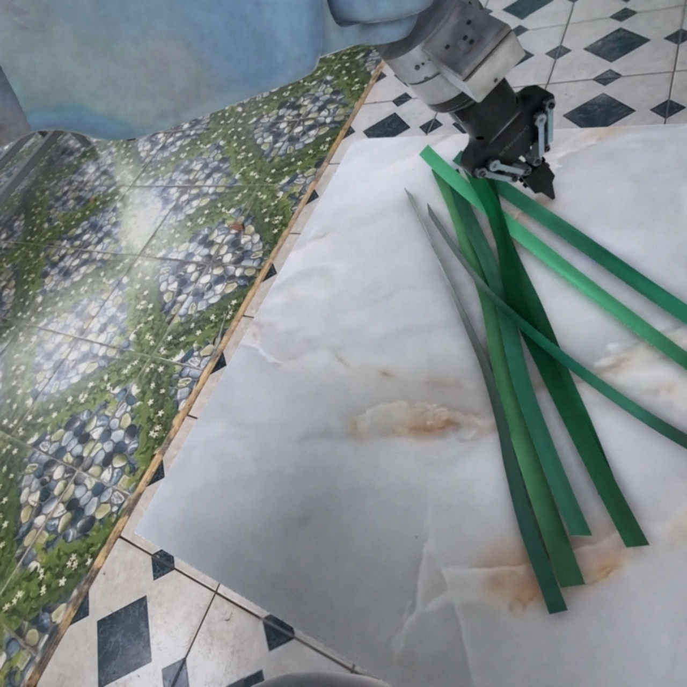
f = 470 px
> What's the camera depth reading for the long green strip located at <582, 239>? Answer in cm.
46
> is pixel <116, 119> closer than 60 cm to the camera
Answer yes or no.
yes
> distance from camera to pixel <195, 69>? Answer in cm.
24
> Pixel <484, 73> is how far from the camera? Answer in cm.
30
